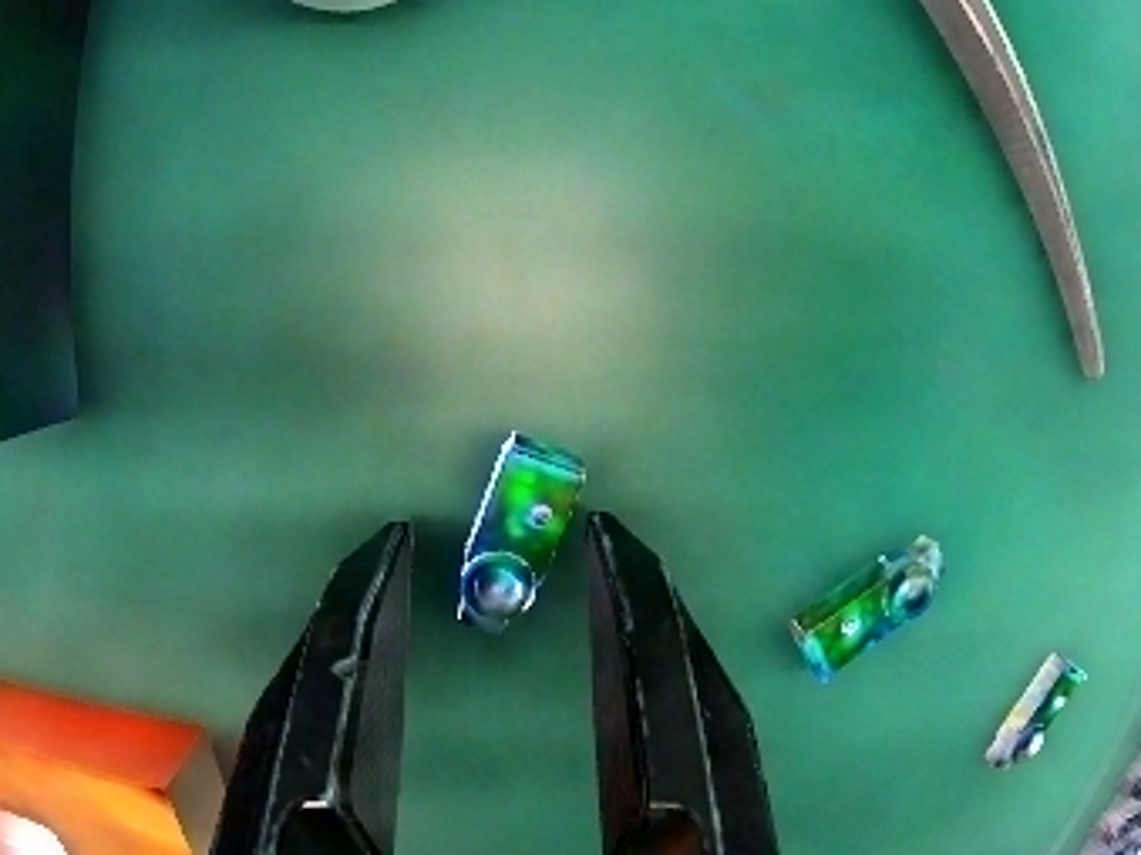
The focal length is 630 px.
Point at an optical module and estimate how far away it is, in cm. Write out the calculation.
Location: (540, 486)
Edge pixels: (474, 520), (555, 552)
Size in pixels = sqrt((555 - 474)^2 + (552 - 520)^2) = 87 px
True size: about 1.4 cm
Depth = focal length * true size / size in pixels = 630 * 1.4 / 87 = 10.1 cm
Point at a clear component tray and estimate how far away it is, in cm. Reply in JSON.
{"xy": [1125, 792], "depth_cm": 11.7}
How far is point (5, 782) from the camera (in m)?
0.096
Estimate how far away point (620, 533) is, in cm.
8.9
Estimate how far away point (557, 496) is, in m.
0.095
